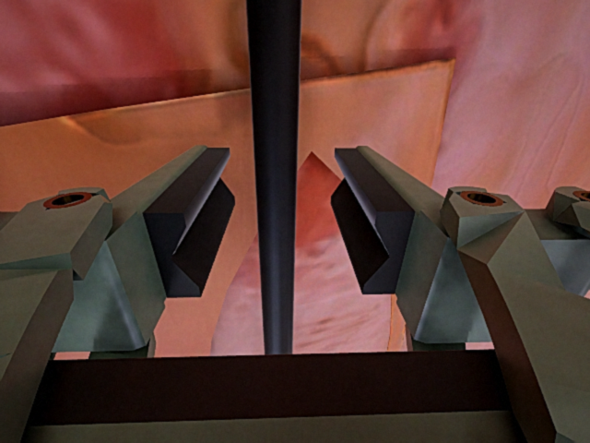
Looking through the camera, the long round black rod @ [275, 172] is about 10.2 centimetres away.
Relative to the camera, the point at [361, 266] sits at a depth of 6.5 centimetres.
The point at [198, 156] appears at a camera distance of 8.4 centimetres.
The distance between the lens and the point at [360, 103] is 12.2 centimetres.
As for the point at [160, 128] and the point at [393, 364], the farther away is the point at [160, 128].
